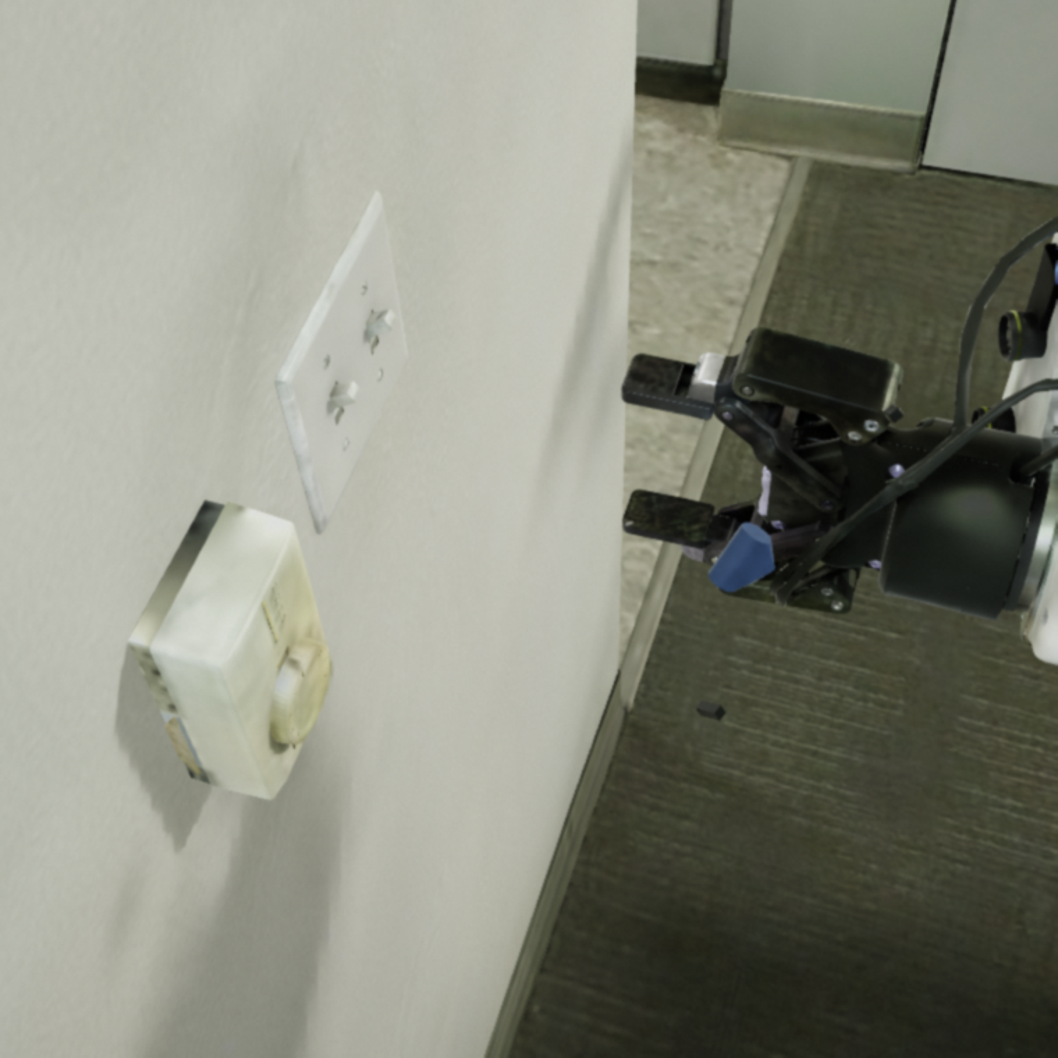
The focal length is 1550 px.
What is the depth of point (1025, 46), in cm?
220.7
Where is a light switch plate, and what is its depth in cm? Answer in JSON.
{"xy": [345, 294], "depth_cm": 69.5}
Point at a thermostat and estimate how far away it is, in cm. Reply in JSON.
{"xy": [220, 592], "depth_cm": 58.7}
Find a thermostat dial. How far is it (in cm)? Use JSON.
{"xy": [290, 688], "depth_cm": 62.0}
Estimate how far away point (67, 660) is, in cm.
54.1
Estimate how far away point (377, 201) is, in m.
0.710
